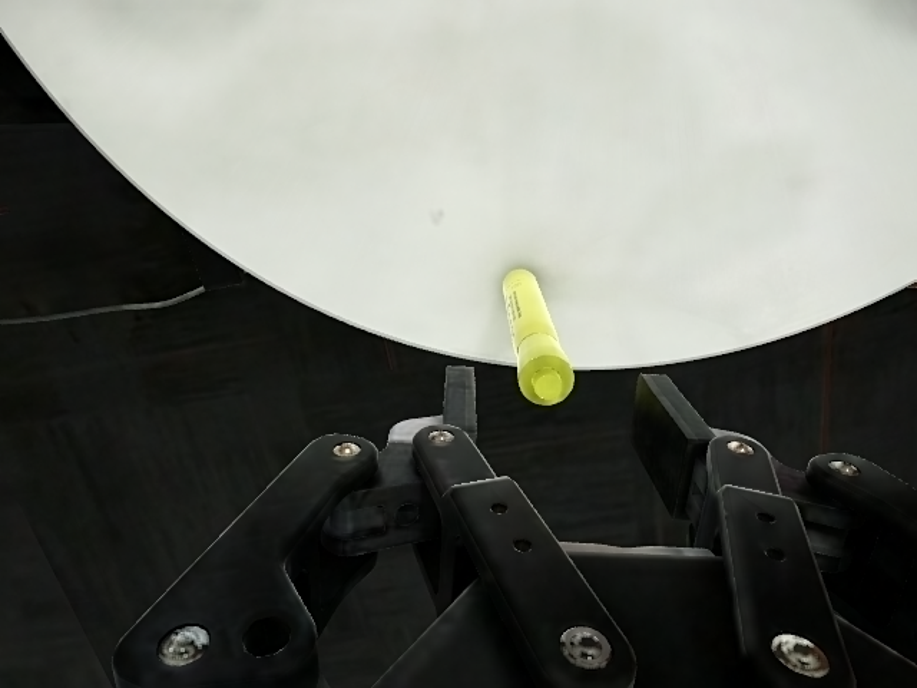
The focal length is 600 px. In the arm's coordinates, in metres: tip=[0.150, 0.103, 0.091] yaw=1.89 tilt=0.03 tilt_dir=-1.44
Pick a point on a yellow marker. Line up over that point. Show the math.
Yellow marker: pixel (520, 308)
Going straight down, the gripper lands at: (541, 365)
Gap right in the image ≈ -0.003 m
Gap up in the image ≈ 0.002 m
Image right, in the arm's axes = (cos(yaw), sin(yaw)) = (cos(1.89), sin(1.89)) = (-0.314, 0.949)
Image up, in the arm's axes = (-sin(yaw), cos(yaw)) = (-0.949, -0.314)
Move = gap right × image right + gap up × image up = -0.003 × (-0.314, 0.949) + 0.002 × (-0.949, -0.314) = (-0.001, -0.003) m
New position = tip + move = (0.150, 0.103) + (-0.001, -0.003) = (0.149, 0.100) m
Length of the move = √((-0.001)² + (-0.003)²) = 0.003 m
Lined up to begin with (within 0.02 m)? 0.003 < 0.02, so yes
